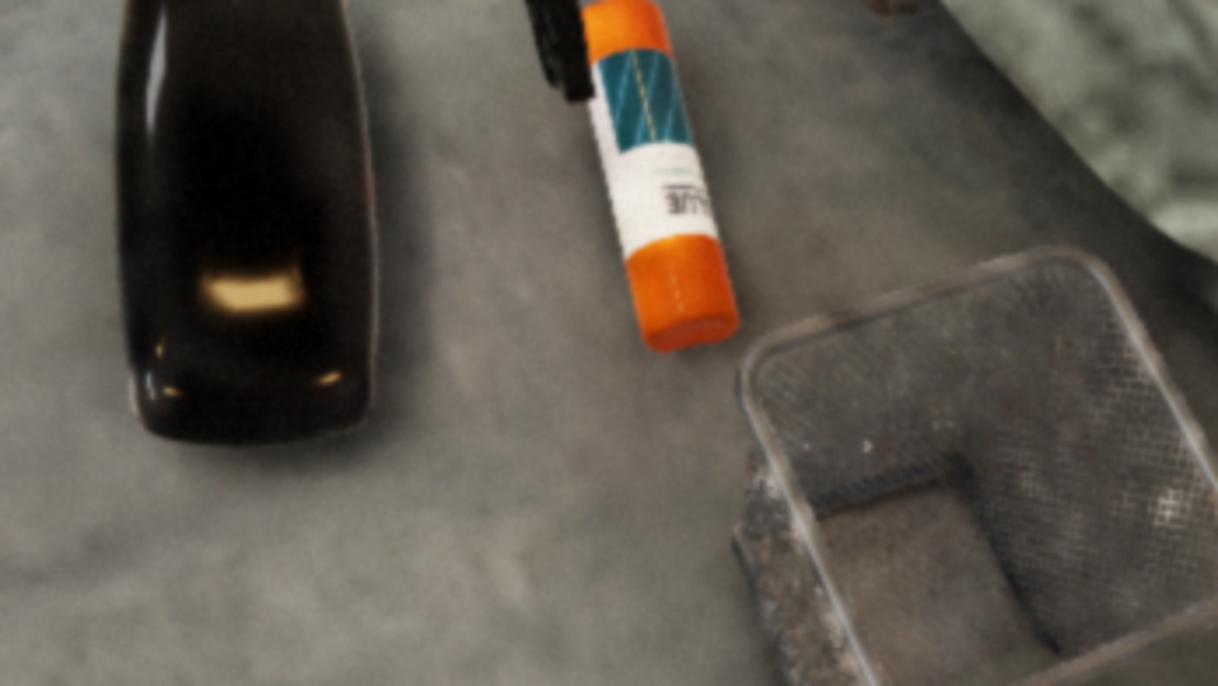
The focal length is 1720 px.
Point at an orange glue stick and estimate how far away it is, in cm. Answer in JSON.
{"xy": [645, 138], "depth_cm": 48.9}
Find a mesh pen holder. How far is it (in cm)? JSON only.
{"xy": [929, 617], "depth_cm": 46.9}
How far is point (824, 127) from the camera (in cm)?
53.1
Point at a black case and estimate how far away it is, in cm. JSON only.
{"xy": [225, 85], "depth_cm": 47.1}
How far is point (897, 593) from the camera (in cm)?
47.1
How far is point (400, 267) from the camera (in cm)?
49.2
